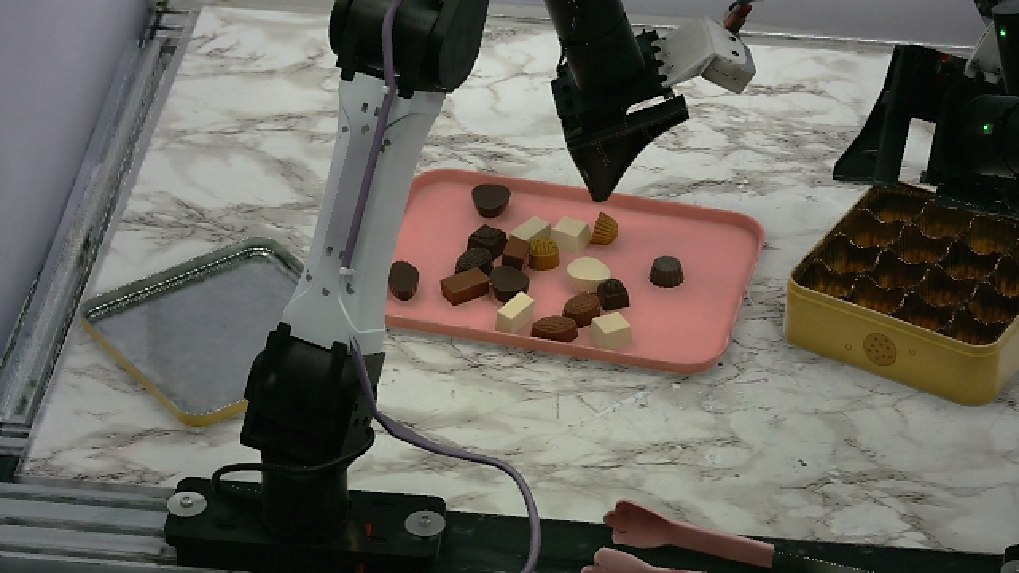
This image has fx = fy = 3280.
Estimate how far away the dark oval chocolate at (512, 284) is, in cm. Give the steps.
Real size ≈ 3.2 cm
Edge pixels: (490, 284), (530, 284)
Size in pixels = 530 - 490 = 40 px
Depth = focal length * real size / size in pixels = 3280 * 3.2 / 40 = 262.4 cm
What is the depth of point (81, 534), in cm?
242.5
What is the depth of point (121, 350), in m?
2.606
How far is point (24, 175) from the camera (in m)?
2.711
